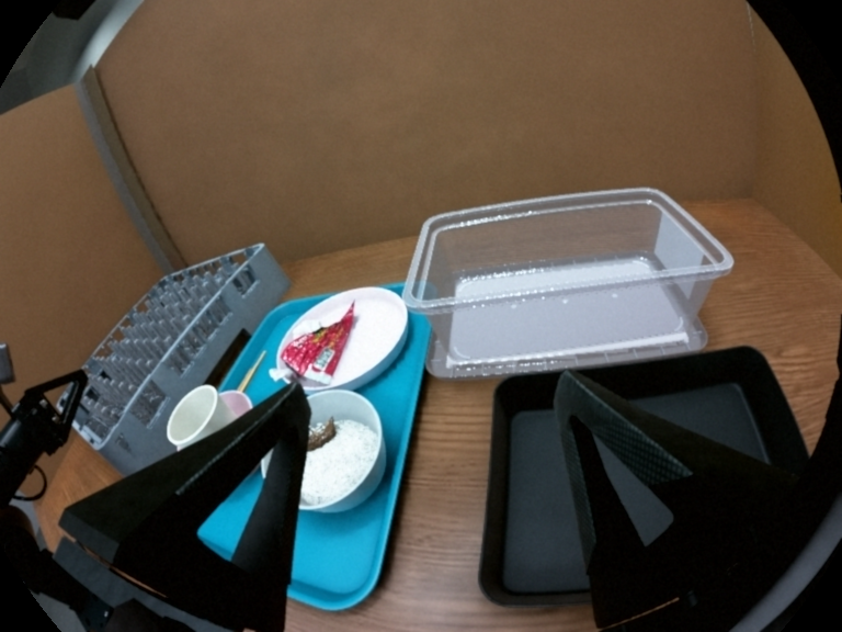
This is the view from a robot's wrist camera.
**how much further forward from fingertips to the clear plastic bin at 504,254
(in centimeters) Leave out the unit.**
32.6

**what depth is point 185,431 at
(in centimeters) Leave out the unit.**
27.9

**Looking at this frame, should the TCP go left to align with the bowl at 345,408?**
Yes

**How far ahead of your fingertips is point 537,507, counting only the way the gripper faces? (in centimeters) Leave out the unit.**
3.4

**would 20 centimetres of forward travel leave the gripper short of the bowl at 345,408**
No

**Estimate the left/right move needed to align the gripper with the red crumpled wrapper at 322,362. (in centimeters)**
12.1 to the left

**How far are you from the brown food scrap at 318,441? Measure from the fingertips. (in centimeters) Leave out the unit.**
21.2

